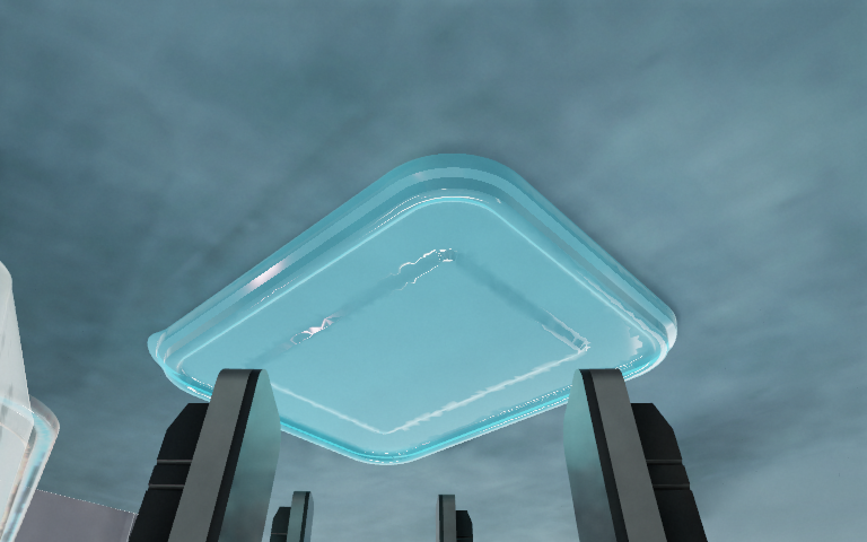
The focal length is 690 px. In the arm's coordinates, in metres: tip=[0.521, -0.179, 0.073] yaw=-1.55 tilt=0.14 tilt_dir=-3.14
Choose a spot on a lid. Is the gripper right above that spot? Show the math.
Lid: pixel (470, 271)
Spot straight below the gripper: (425, 144)
Error right in the image ≈ 0.011 m
Error up in the image ≈ -0.037 m
Image right, in the arm's axes = (cos(yaw), sin(yaw)) = (cos(-1.55), sin(-1.55)) = (0.021, -1.000)
Image up, in the arm's axes = (-sin(yaw), cos(yaw)) = (1.000, 0.021)
Move = error right × image right + error up × image up = 0.011 × (0.021, -1.000) + (-0.037) × (1.000, 0.021) = (-0.037, -0.012) m
Goal = tip + move = (0.521, -0.179) + (-0.037, -0.012) = (0.484, -0.191) m
Distance to move = √((-0.037)² + (-0.012)²) = 0.039 m
Lined up (within 0.02 m)? 0.039 ≥ 0.02, so no
